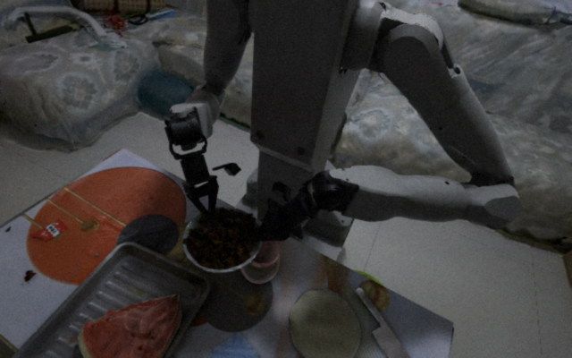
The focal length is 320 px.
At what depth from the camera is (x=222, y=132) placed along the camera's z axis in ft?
7.141

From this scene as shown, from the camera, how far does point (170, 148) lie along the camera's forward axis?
0.722 meters

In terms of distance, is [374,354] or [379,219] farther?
[374,354]

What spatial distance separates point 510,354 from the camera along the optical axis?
135.1 centimetres

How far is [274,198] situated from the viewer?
1.078 meters

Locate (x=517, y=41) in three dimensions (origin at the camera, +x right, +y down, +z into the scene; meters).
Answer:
(1.305, -0.772, 1.793)

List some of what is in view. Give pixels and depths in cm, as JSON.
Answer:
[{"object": "knife", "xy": [388, 345], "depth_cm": 79.0}, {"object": "oval mat", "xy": [337, 321], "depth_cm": 81.7}, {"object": "glass jar", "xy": [268, 271], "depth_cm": 83.1}]

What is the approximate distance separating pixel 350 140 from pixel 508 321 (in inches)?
45.13

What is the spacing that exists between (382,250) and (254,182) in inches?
30.82

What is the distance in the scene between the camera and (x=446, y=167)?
1683 millimetres

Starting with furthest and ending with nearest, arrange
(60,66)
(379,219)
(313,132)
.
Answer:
(60,66), (313,132), (379,219)

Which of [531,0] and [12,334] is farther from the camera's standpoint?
[531,0]

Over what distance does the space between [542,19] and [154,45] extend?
2.277 meters

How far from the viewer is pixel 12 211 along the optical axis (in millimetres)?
1565

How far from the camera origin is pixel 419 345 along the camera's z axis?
2.643 ft

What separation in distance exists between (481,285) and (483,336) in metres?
0.254

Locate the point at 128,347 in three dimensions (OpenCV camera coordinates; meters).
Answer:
(-0.315, 0.336, 0.636)

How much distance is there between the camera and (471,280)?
158.1cm
